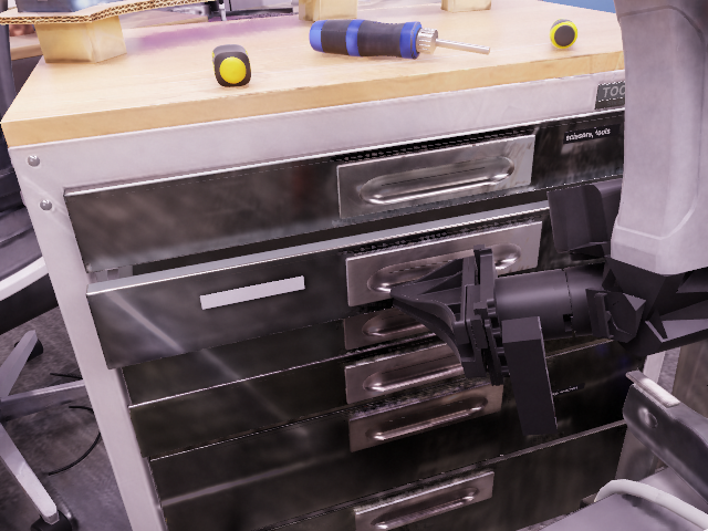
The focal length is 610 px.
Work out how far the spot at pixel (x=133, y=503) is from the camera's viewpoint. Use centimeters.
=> 66.1 cm.
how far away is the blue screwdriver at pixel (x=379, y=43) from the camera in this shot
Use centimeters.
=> 58.9 cm.
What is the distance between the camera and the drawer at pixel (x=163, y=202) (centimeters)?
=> 50.9 cm.
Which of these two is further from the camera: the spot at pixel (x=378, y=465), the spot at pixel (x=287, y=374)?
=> The spot at pixel (x=378, y=465).
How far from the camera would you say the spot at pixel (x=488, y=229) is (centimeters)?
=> 59.3 cm.
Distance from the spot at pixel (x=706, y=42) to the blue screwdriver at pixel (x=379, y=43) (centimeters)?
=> 31.0 cm.
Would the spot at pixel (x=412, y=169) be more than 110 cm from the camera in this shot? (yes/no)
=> No.
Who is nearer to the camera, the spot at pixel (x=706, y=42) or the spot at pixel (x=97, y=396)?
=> The spot at pixel (x=706, y=42).
